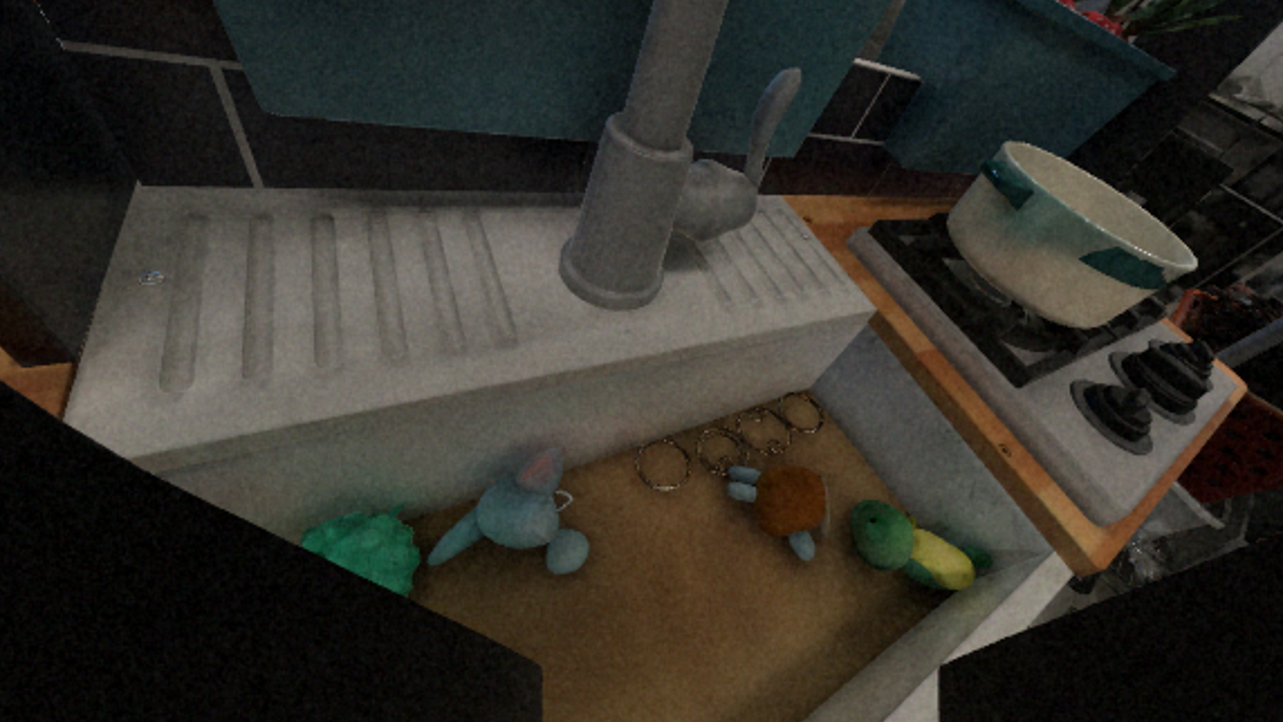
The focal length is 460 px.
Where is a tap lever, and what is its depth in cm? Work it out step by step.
Position in the image: (790, 79)
Opposite edges: (745, 176), (789, 69)
Span in pixels = √((789 - 745)² + (176 - 69)²) = 116 px
Physical span ≈ 4.7 cm
Distance = focal length · physical span / span in pixels = 460 · 4.7 / 116 = 18.6 cm
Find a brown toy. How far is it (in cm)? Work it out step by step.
Position in the image: (790, 485)
Opposite edges: (743, 466), (829, 529)
Span in pixels = √((829 - 743)² + (529 - 466)²) = 107 px
Physical span ≈ 6.0 cm
Distance = focal length · physical span / span in pixels = 460 · 6.0 / 107 = 25.8 cm
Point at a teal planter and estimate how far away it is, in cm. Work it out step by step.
Position in the image: (988, 72)
Opposite edges: (957, 172), (1057, 0)
Span in pixels = √((1057 - 957)² + (172 - 0)²) = 199 px
Physical span ≈ 13.3 cm
Distance = focal length · physical span / span in pixels = 460 · 13.3 / 199 = 30.7 cm
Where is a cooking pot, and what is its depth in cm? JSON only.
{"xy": [1093, 267], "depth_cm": 24.5}
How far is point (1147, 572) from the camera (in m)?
0.816
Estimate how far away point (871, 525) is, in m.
0.248
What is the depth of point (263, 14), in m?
0.127
